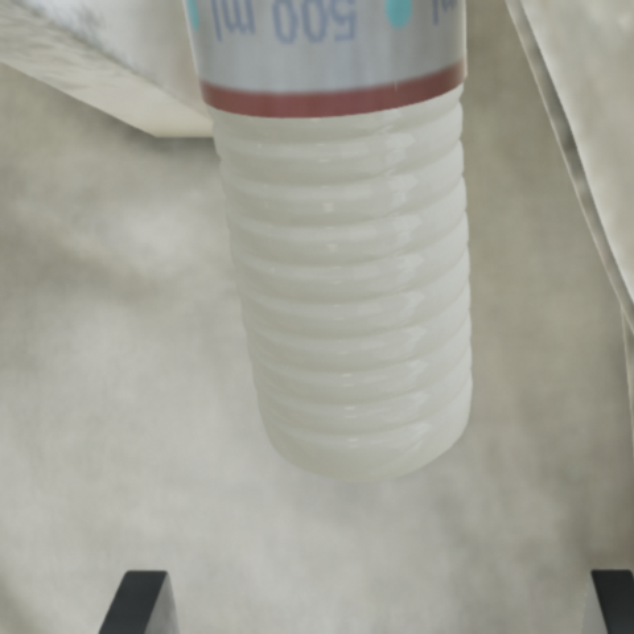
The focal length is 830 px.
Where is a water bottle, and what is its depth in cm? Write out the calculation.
Location: (386, 268)
Endpoints: (229, 241), (468, 237)
Apparent size = sqrt((468 - 229)**2 + (241 - 237)**2) = 239 px
Physical size ~ 5.7 cm
Distance = focal length * physical size / apparent size = 830 * 5.7 / 239 = 19.8 cm
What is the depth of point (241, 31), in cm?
16.1
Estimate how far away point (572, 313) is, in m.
0.24
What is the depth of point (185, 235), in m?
0.25
